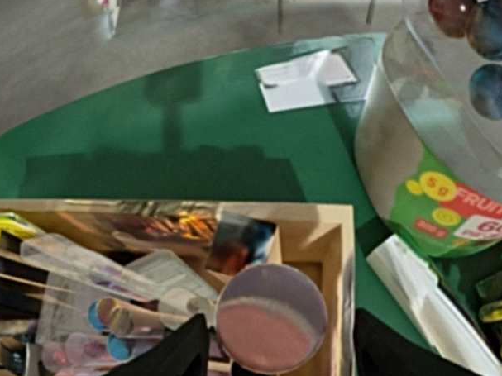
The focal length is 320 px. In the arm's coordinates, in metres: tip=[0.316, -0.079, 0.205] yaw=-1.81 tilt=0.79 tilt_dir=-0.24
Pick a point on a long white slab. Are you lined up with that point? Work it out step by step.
Long white slab: at (410, 281)
Where the gripper would land if it went straight down: (281, 331)
Offset right in the image ≈ 0.090 m
Offset up in the image ≈ 0.027 m
Image right, in the arm's axes = (cos(yaw), sin(yaw)) = (cos(-1.81), sin(-1.81)) = (-0.237, -0.972)
Image up, in the arm's axes = (-sin(yaw), cos(yaw)) = (0.972, -0.237)
Move = offset right × image right + offset up × image up = 0.090 × (-0.237, -0.972) + 0.027 × (0.972, -0.237) = (0.005, -0.094) m
New position = tip + move = (0.316, -0.079) + (0.005, -0.094) = (0.321, -0.173) m
Distance to move = √(0.005² + (-0.094)²) = 0.094 m
Lined up (within 0.02 m)? 0.094 ≥ 0.02, so no
